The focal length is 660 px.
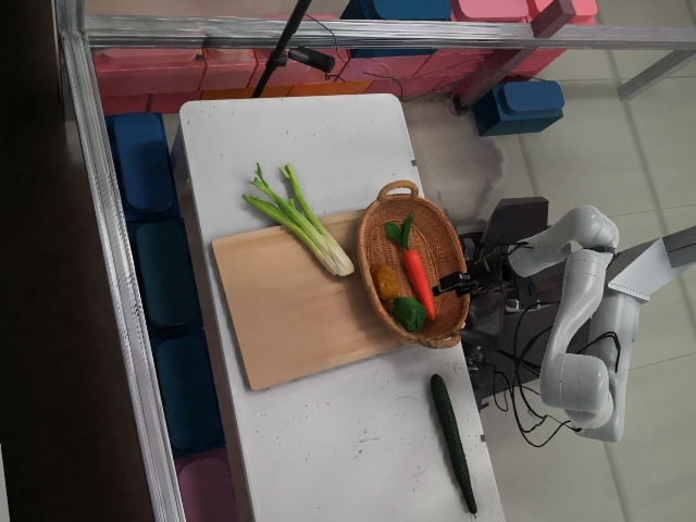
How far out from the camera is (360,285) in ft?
5.213

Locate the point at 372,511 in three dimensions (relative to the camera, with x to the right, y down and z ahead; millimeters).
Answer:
(55, 567, 1484)

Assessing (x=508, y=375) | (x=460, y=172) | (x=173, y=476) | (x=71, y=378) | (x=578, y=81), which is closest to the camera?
(x=173, y=476)

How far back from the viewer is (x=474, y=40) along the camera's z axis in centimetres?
205.6

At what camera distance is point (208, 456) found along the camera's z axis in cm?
163.0

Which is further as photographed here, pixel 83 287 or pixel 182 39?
pixel 83 287

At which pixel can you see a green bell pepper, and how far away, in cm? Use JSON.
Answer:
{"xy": [408, 313], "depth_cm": 151.5}

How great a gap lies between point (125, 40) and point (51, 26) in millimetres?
582

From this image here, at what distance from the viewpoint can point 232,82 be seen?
2030 mm

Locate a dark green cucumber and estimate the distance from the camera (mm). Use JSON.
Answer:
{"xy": [461, 479], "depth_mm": 1547}

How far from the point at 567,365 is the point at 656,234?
6.425ft

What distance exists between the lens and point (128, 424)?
1.865 meters

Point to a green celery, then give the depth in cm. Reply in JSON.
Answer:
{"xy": [338, 263], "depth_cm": 153.7}

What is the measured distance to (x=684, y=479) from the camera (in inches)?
98.78

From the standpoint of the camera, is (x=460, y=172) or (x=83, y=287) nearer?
(x=83, y=287)

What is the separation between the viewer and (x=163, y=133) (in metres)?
1.780

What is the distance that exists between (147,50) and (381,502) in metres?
1.324

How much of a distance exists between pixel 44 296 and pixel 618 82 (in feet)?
8.130

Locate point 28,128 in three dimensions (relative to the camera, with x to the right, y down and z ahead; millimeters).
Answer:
(-956, -396, 1966)

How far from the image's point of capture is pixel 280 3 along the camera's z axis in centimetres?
238.6
